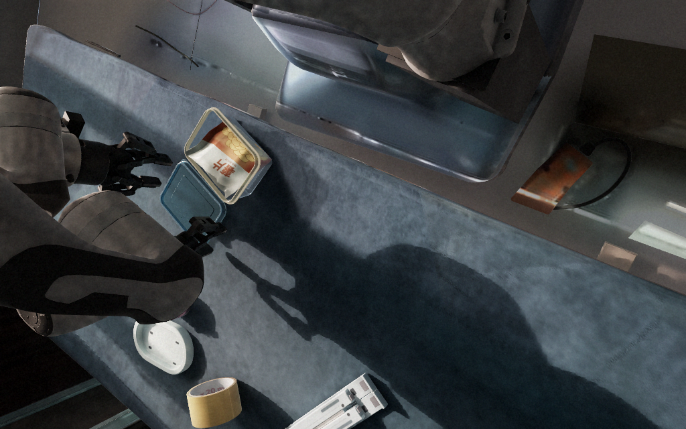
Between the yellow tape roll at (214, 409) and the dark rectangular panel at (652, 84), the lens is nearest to the yellow tape roll.
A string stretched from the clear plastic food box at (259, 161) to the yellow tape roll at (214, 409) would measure 43 centimetres.
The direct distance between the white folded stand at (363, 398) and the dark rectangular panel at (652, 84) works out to 102 centimetres.
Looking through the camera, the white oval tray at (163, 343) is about 95 centimetres away.
